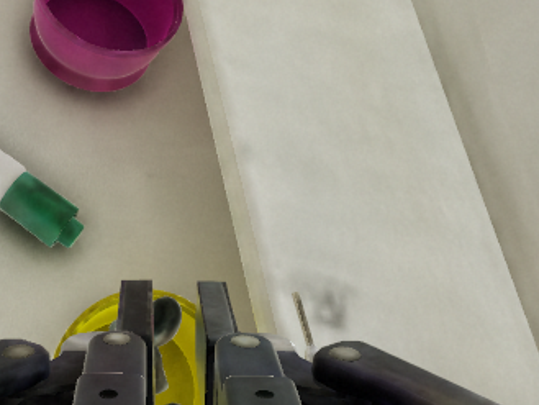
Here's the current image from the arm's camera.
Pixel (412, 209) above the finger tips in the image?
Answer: yes
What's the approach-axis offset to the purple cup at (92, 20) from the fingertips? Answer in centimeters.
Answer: 16.7 cm
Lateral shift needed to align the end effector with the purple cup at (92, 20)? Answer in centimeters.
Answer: 3.3 cm left
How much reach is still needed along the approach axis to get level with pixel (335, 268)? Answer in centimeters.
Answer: 4.2 cm
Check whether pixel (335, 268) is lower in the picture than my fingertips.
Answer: no
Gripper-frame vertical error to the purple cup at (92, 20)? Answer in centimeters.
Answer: 6.2 cm up
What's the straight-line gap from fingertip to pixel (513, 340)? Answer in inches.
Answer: 4.6 in
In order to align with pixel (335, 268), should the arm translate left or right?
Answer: right
